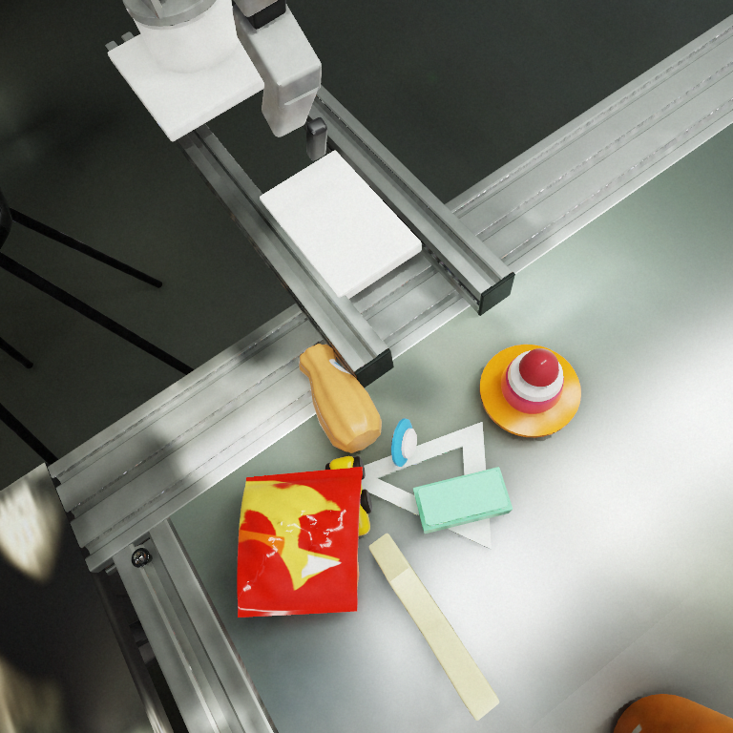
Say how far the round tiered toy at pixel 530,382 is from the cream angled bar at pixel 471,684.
0.168 m or so.

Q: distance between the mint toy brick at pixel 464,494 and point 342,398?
They're about 0.098 m apart.

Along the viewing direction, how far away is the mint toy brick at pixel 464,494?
I'd estimate 0.322 m.

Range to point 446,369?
0.384 m from the camera.

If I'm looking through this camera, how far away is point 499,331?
It's about 0.391 m away.

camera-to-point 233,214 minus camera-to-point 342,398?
Looks like 0.081 m.

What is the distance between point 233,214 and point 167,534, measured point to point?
~0.250 m

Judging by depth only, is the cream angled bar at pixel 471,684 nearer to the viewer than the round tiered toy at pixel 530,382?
Yes

